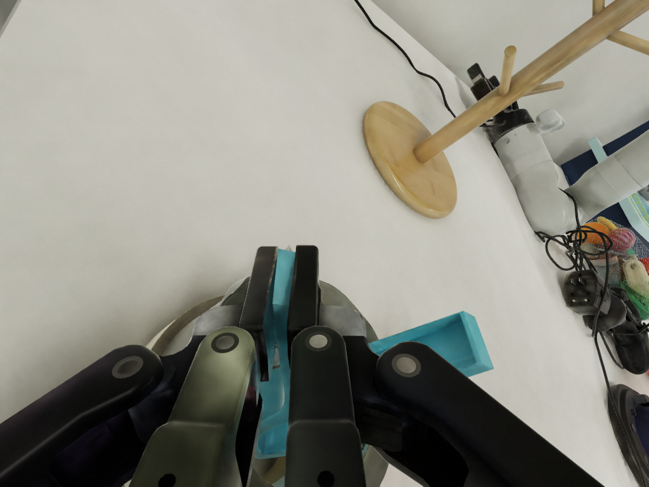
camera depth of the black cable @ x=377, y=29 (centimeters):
57.9
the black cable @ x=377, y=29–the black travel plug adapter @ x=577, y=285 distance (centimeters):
51.9
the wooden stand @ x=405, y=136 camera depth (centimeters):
45.6
